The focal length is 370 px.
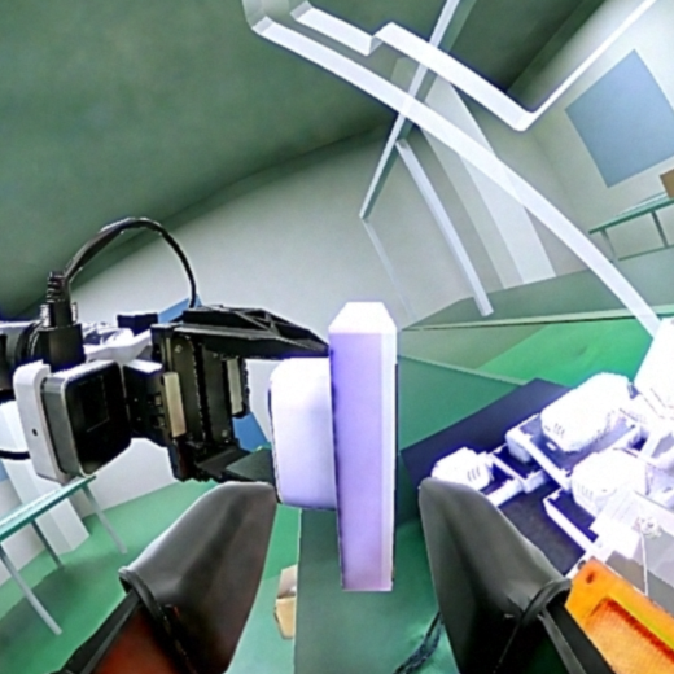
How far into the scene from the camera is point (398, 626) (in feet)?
0.80

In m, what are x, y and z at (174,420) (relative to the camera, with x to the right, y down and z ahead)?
(-0.074, 0.039, 0.156)

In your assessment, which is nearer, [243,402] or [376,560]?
[376,560]

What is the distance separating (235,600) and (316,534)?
1.562ft

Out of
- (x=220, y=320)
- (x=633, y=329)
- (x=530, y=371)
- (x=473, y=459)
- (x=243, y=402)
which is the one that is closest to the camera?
(x=220, y=320)

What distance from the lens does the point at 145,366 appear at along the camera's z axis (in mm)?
154

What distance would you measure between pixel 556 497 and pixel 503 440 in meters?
0.17

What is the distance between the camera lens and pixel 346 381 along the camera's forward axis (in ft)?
0.29

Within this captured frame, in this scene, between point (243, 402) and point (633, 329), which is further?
point (633, 329)

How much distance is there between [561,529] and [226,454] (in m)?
0.25

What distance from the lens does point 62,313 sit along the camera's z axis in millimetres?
123

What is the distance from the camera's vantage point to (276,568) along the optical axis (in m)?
1.62

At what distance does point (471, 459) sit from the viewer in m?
0.35

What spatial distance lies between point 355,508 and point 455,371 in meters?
0.90

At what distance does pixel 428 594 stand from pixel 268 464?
0.769 ft

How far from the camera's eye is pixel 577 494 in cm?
22.1

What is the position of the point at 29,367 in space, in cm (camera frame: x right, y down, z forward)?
(-12.1, 1.4, 11.0)

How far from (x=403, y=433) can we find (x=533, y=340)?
1.398 feet

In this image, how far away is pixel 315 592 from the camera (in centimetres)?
33.9

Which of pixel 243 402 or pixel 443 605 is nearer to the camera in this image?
pixel 443 605

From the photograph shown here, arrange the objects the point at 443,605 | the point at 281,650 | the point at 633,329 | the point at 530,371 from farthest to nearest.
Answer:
1. the point at 281,650
2. the point at 530,371
3. the point at 633,329
4. the point at 443,605

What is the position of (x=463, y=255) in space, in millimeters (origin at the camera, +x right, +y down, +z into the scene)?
(537, -343, 1484)

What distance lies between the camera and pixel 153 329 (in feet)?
0.51
